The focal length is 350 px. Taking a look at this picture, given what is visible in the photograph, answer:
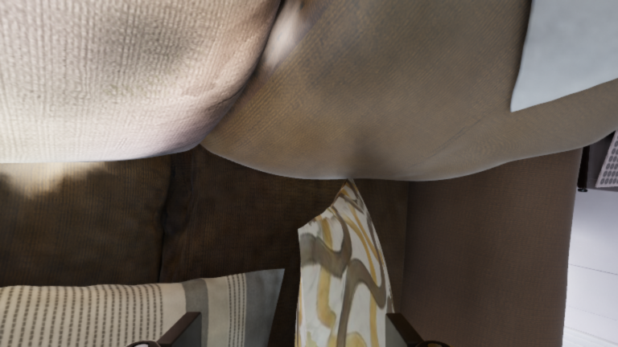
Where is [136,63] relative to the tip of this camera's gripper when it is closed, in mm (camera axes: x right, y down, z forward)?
(-111, -152, 65)

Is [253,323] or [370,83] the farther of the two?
[253,323]

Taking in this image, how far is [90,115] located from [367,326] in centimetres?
28.7

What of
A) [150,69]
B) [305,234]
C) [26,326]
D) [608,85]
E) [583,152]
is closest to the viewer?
[305,234]

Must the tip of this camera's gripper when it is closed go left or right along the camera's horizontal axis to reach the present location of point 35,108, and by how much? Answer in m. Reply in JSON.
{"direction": "left", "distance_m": 0.181}

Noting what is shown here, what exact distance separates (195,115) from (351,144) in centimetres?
17.8

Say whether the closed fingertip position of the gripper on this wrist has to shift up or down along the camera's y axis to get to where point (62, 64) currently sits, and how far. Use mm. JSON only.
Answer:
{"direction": "up", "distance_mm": 143}

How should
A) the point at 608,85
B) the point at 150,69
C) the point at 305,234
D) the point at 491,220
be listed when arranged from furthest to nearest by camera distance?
1. the point at 491,220
2. the point at 608,85
3. the point at 150,69
4. the point at 305,234

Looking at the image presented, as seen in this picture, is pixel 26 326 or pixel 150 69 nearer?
pixel 150 69

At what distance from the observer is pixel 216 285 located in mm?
413

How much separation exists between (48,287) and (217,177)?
0.790ft

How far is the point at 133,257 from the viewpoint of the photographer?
19.41 inches

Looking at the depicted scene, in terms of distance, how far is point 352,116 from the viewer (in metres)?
0.366

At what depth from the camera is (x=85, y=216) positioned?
1.464 feet

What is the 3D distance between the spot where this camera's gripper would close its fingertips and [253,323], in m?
0.286

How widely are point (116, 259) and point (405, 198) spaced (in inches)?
24.18

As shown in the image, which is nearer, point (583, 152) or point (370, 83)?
point (370, 83)

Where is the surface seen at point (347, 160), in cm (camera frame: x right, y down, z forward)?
(4.9, -1.7, 45.1)

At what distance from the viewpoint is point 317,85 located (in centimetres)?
33.1

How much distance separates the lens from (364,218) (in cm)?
46.6

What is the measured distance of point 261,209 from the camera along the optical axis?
1.872ft

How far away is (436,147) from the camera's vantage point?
0.459 metres

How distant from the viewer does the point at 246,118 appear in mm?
388

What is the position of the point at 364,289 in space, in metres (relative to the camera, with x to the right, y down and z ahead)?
(0.052, 0.109, 0.327)

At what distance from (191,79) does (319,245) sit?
6.42 inches

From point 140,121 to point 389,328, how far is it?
25.1 cm

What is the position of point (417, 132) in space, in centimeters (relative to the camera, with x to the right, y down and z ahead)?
(12.8, -4.8, 41.3)
